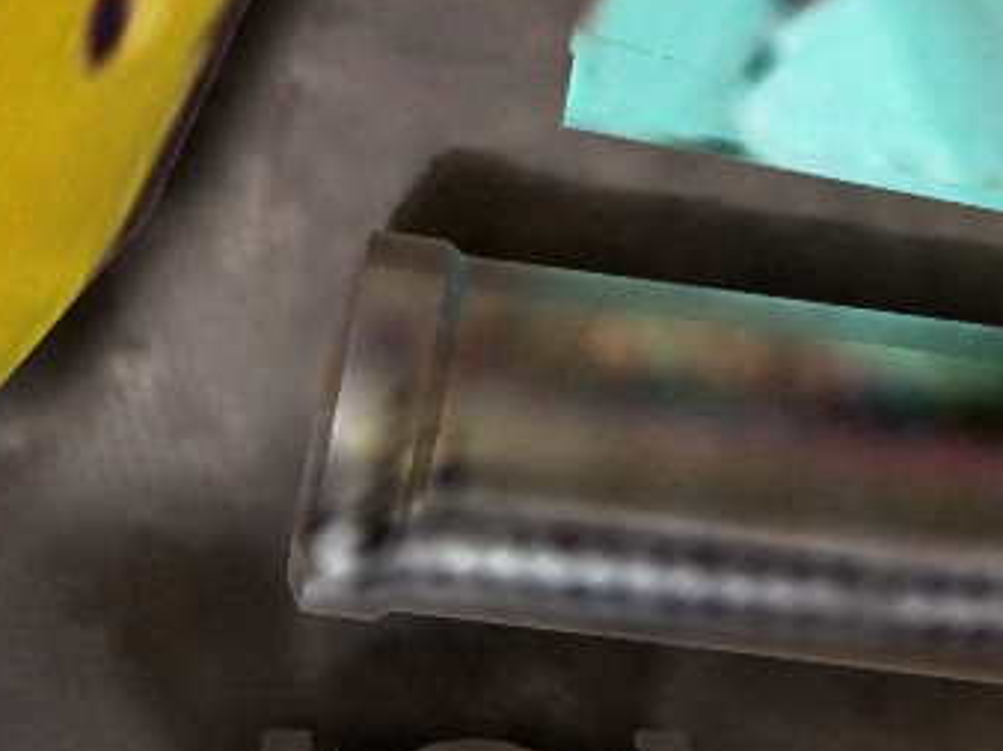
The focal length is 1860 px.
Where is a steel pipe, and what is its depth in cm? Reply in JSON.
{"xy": [488, 470], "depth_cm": 13.6}
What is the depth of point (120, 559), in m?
0.173
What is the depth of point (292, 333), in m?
0.168
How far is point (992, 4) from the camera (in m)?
0.157
